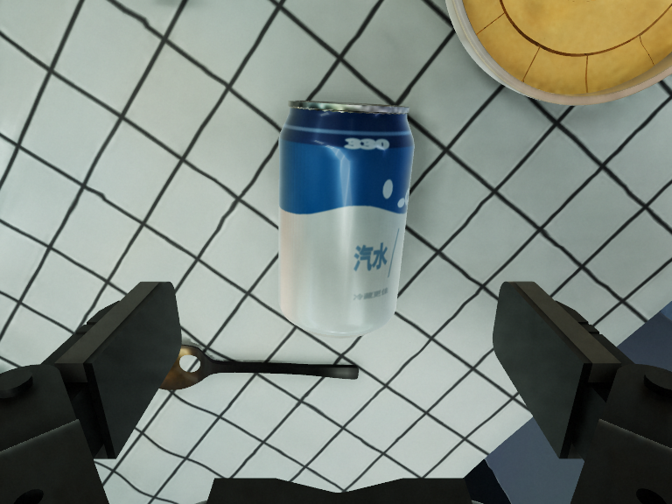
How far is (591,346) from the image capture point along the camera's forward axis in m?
0.076

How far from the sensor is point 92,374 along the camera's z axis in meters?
0.072

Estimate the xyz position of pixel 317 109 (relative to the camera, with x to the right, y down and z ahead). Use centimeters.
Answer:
(-0.8, -5.7, 16.6)

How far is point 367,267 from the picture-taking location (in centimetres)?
18.3

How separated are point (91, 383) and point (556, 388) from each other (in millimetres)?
87

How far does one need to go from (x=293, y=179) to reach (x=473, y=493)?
0.530 meters

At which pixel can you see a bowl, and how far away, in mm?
[653, 79], 162 mm

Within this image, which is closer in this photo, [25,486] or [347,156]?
[25,486]

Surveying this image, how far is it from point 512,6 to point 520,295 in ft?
0.437

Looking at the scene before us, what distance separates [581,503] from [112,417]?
76mm

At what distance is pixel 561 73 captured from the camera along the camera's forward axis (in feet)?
0.559

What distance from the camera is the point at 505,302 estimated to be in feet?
0.341

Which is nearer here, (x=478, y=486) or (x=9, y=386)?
(x=9, y=386)

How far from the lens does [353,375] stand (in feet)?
0.899

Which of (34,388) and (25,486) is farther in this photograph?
(34,388)

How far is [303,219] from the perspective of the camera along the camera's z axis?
0.587ft

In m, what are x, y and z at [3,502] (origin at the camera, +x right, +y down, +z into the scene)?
(-0.033, 0.025, 0.040)

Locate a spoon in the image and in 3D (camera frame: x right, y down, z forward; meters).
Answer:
(181, 380), at (-0.103, 0.085, 0.273)

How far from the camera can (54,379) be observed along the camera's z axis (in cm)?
6.6
